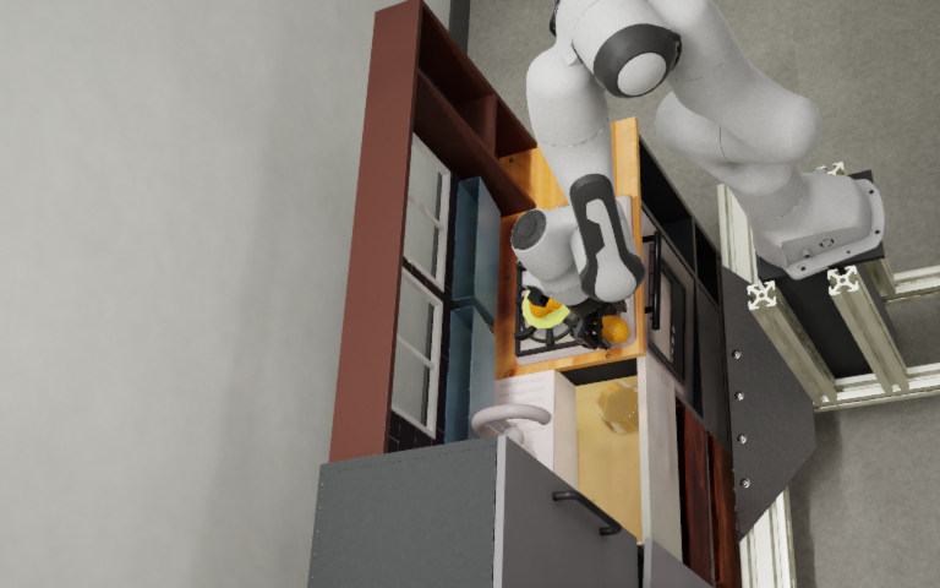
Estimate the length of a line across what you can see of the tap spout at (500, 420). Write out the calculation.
Actual size ≈ 13.1 cm
Edges: (471, 426), (546, 411)
Apparent size = sqrt((546 - 471)^2 + (426 - 411)^2) = 76 px
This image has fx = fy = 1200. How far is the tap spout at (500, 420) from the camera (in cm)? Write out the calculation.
Distance from the camera = focal length * actual size / apparent size = 1200 * 13.1 / 76 = 206.8 cm
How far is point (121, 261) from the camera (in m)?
2.060
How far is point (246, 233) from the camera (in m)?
2.399
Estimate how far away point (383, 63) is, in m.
2.062
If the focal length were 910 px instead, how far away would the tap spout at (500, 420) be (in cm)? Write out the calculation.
Distance from the camera = focal length * actual size / apparent size = 910 * 13.1 / 76 = 156.9 cm
